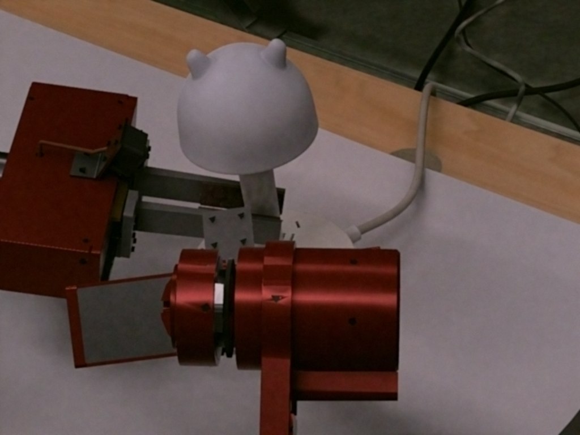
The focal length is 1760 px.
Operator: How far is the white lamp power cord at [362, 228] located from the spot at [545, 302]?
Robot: Roughly 0.4ft.
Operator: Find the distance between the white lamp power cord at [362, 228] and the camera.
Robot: Roughly 4.0ft.
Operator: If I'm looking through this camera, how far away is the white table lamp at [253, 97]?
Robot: Roughly 3.5ft.
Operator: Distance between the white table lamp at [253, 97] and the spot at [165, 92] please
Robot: Roughly 1.2ft.
